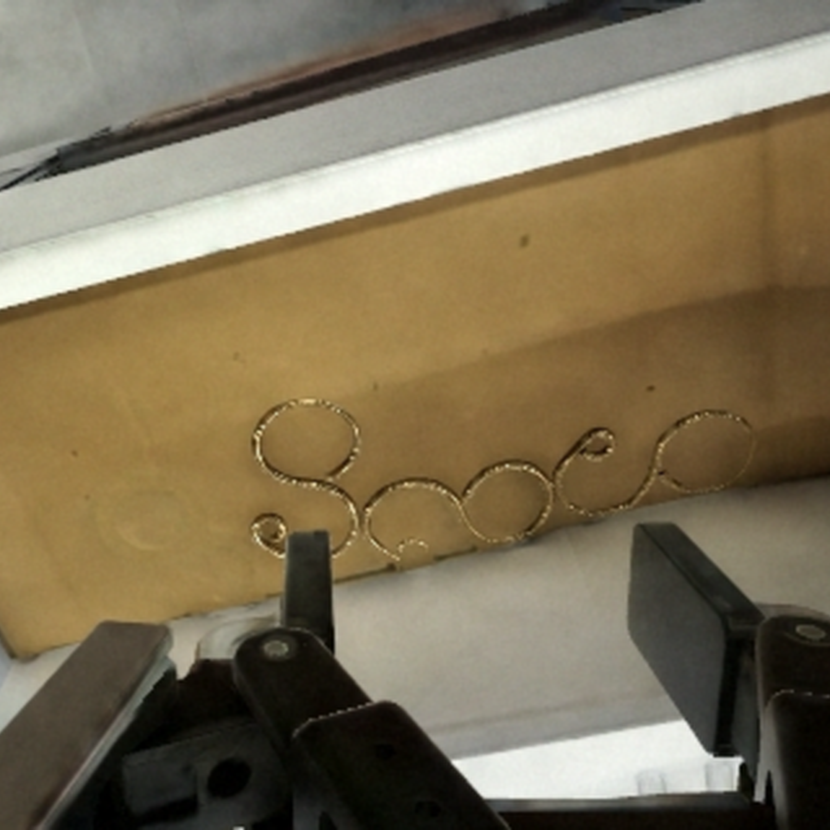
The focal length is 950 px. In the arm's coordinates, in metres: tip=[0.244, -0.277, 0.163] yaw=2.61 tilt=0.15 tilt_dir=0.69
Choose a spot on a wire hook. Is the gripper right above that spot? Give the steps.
Wire hook: at (649, 478)
Going straight down, the gripper lands at: (424, 316)
Offset right in the picture ~ 0.083 m
Offset up in the picture ~ -0.067 m
Picture right, in the arm's axes = (cos(yaw), sin(yaw)) = (cos(2.61), sin(2.61)) = (-0.862, 0.507)
Picture up, in the arm's axes = (-sin(yaw), cos(yaw)) = (-0.507, -0.862)
Move = offset right * picture right + offset up * picture up = 0.083 * (-0.862, 0.507) + (-0.067) * (-0.507, -0.862) = (-0.038, 0.100) m
Goal = tip + move = (0.244, -0.277) + (-0.038, 0.100) = (0.206, -0.177) m
Length of the move = sqrt((-0.038)**2 + 0.100**2) = 0.107 m
Lined up (within 0.02 m)? 0.107 >= 0.02, so no
